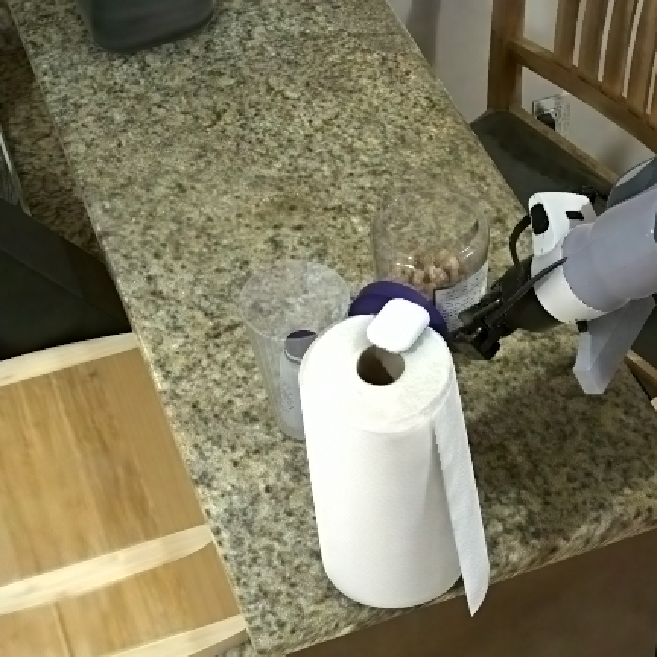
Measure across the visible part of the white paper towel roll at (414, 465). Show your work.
Physical span: about 15.0 cm
Endpoints: (311, 482), (471, 456)
Span in the image = sqrt((471 - 311)^2 + (482 - 456)^2) = 162 px
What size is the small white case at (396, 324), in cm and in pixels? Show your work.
Physical span: about 4.4 cm
Endpoints: (379, 311), (416, 340)
Span in the image = sqrt((416 - 379)^2 + (340 - 311)^2) = 47 px
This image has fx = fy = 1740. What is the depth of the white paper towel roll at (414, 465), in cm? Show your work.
Depth = focal length * physical span / span in the image = 1740 * 15.0 / 162 = 161.1 cm
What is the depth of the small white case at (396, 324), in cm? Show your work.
Depth = focal length * physical span / span in the image = 1740 * 4.4 / 47 = 162.9 cm
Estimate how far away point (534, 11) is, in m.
2.878
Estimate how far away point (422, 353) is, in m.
1.562
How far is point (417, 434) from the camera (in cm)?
152.3
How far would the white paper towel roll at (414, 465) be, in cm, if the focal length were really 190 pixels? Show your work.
Depth = focal length * physical span / span in the image = 190 * 15.0 / 162 = 17.6 cm
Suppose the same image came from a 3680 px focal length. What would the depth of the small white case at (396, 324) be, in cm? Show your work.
Depth = focal length * physical span / span in the image = 3680 * 4.4 / 47 = 344.5 cm
